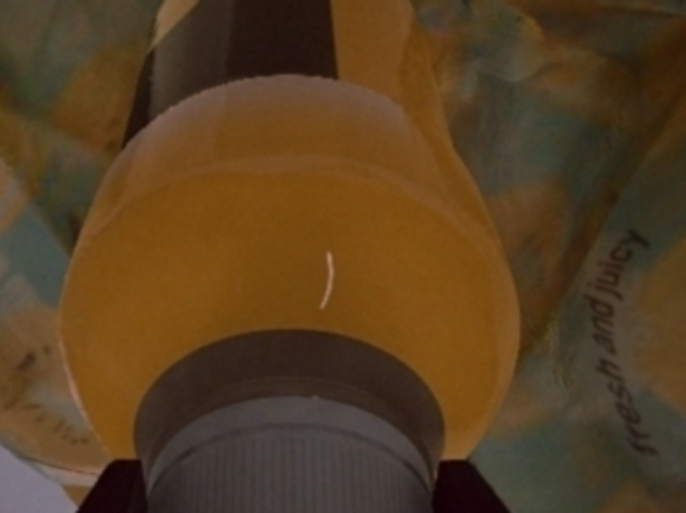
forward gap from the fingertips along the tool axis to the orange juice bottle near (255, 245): 0.018 m
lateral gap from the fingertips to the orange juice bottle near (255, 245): 0.004 m to the left
